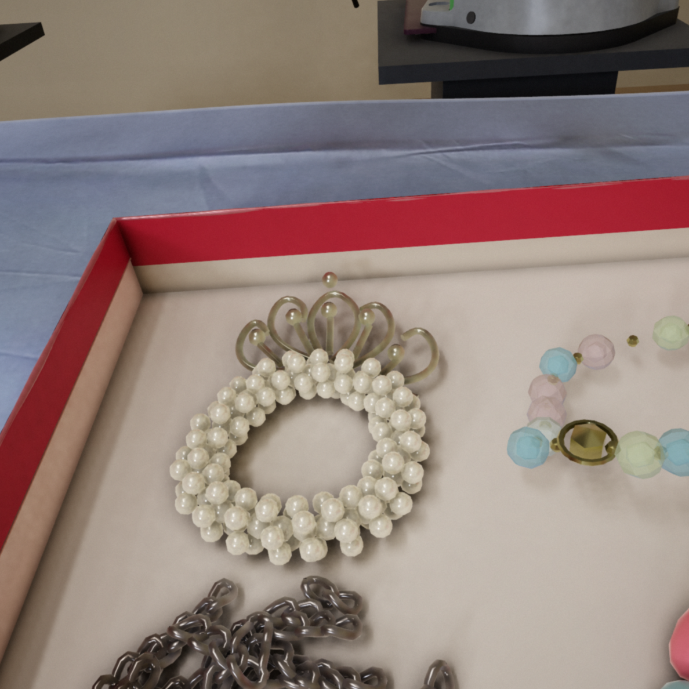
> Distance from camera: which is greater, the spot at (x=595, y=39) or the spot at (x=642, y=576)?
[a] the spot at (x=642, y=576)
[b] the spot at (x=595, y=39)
[b]
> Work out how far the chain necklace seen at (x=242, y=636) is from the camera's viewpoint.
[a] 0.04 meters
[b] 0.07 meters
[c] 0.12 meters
[c]
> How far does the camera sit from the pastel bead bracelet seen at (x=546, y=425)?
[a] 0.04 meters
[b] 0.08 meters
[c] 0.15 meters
[c]
